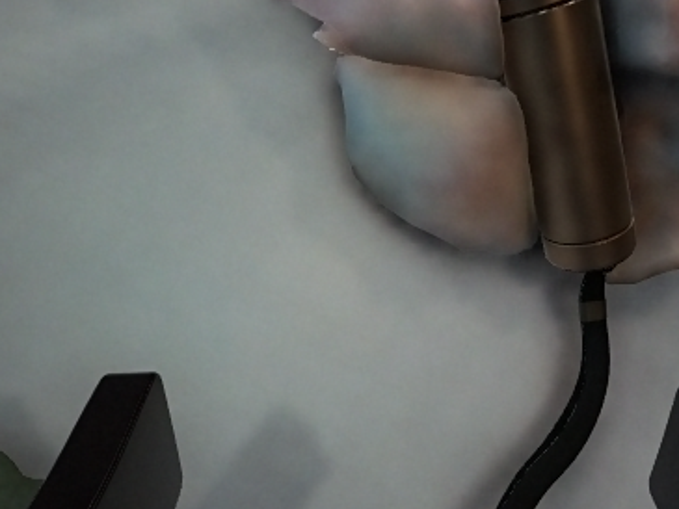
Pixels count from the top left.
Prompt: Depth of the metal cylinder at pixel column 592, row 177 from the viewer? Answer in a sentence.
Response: In this image, the depth of the metal cylinder at pixel column 592, row 177 is roughly 0.144 m.

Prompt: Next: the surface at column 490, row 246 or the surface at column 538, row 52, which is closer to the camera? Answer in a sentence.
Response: Between the surface at column 490, row 246 and the surface at column 538, row 52, the one closer to the camera is the surface at column 538, row 52.

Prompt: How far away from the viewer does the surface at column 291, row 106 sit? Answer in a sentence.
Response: The distance between the lens and the surface at column 291, row 106 is 0.157 m.

